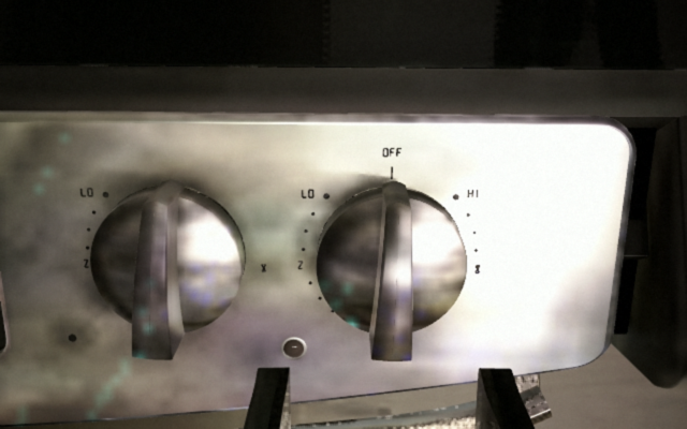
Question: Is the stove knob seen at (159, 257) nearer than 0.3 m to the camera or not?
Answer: yes

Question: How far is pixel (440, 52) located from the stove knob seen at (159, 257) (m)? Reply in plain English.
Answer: That's roughly 0.117 m.

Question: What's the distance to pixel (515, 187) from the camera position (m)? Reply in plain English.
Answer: Roughly 0.271 m.

